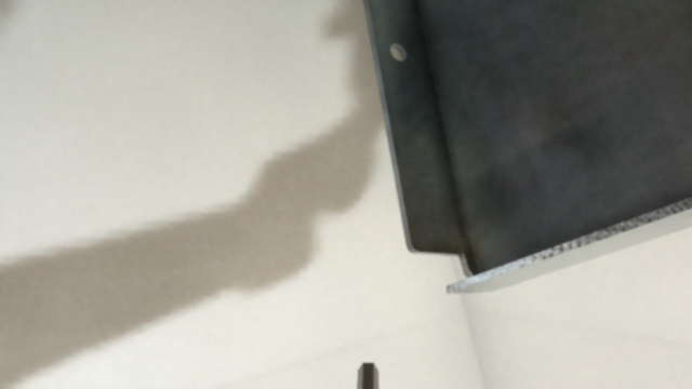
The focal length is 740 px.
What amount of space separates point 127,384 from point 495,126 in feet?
2.054

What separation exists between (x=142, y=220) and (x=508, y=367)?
46.8 cm

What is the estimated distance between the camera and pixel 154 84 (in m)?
0.847

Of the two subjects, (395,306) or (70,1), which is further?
(395,306)

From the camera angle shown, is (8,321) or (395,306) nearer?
(8,321)

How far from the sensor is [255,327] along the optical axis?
2.645 feet

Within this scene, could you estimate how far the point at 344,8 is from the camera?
104.4 centimetres

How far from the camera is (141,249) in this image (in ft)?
2.532

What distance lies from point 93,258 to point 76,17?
0.916ft

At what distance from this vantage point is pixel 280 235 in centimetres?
86.3

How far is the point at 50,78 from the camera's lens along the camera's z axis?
2.580ft

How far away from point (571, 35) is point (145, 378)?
65.6cm

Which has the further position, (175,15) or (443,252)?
(175,15)

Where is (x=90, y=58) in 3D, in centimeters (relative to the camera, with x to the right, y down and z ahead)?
(-28.3, -15.0, 81.8)

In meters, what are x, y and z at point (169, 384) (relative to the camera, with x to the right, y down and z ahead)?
(-0.176, 0.189, 0.738)

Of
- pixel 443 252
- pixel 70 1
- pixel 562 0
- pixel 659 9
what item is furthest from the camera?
pixel 70 1

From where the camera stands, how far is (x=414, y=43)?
0.664 feet

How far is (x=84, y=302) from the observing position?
724 millimetres

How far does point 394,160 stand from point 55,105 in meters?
0.678

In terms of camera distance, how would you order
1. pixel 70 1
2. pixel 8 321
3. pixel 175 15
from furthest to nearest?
pixel 175 15 → pixel 70 1 → pixel 8 321

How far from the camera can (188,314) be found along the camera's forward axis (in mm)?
773

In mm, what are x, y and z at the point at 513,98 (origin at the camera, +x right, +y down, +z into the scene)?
(39, -23, 174)
